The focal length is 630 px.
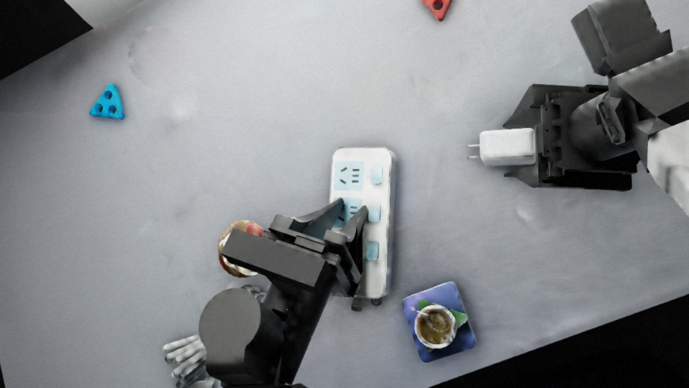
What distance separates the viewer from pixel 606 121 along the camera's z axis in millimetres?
465

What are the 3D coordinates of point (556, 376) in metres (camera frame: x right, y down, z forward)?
(0.388, 0.332, 1.150)

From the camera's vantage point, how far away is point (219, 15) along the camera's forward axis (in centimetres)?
82.7

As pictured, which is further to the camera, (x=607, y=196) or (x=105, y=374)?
(x=105, y=374)

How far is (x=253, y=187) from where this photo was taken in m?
0.779

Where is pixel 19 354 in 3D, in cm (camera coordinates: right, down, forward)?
(-44.0, 21.7, 85.1)

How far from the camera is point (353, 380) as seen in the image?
710 mm

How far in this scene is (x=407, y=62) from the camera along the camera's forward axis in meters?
0.740

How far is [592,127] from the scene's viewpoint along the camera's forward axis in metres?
0.547

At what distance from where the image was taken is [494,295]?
676 mm

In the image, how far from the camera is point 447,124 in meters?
0.716

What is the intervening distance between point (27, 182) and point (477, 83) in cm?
63.1

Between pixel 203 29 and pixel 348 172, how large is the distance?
0.976 feet

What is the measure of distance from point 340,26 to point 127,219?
372 millimetres

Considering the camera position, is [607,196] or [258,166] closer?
[607,196]

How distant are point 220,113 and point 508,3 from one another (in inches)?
14.74

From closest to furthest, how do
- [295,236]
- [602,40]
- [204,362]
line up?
1. [602,40]
2. [295,236]
3. [204,362]
